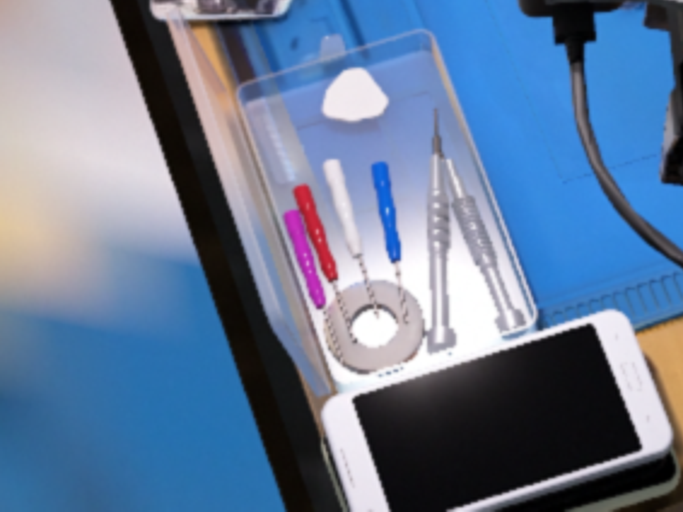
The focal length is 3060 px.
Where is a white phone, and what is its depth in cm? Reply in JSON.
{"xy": [454, 440], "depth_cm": 140.0}
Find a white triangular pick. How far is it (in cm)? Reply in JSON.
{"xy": [348, 90], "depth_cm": 152.6}
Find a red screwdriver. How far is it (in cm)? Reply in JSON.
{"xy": [329, 269], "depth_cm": 147.3}
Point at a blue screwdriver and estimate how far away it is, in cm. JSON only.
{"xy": [380, 189], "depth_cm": 149.2}
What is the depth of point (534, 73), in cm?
153.4
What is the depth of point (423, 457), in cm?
139.8
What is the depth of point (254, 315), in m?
1.958
